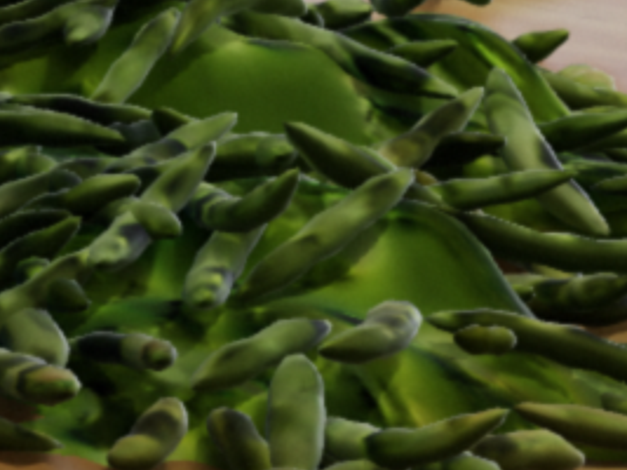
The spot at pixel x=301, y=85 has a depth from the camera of 1347 millimeters.
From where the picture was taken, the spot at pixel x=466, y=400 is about 1147 millimeters away.
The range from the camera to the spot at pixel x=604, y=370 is 1171 millimeters.
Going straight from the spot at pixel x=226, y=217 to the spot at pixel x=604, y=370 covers 84 millimeters.
